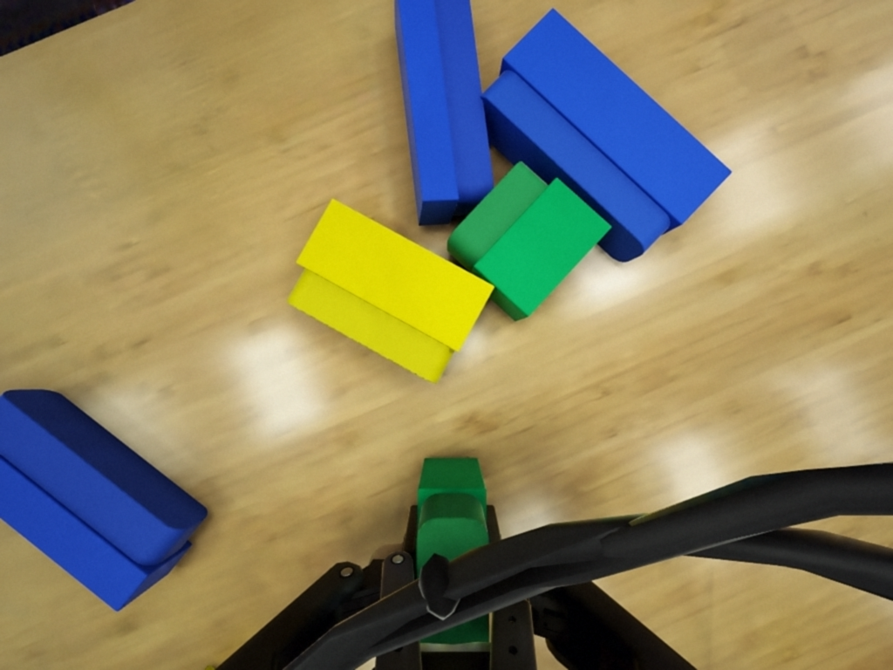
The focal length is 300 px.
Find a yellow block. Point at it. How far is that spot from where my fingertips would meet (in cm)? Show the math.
Where the fingertips would meet: pixel (451, 525), depth ≈ 16.3 cm
Yellow block: pixel (368, 305), depth ≈ 15.6 cm
Ahead = object depth - fingertip depth = 15.6 - 16.3 = -0.7 cm
Right of the fingertips ≈ -4.2 cm
Down from the fingertips ≈ -11.7 cm
Total distance = √(ahead² + right² + down²) = √((-0.7)² + (-4.2)² + (-11.7)²) = 12.5 cm
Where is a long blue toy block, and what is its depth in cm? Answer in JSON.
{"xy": [57, 473], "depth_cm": 15.5}
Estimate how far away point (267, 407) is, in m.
0.184
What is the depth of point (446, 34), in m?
0.162
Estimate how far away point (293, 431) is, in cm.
18.3
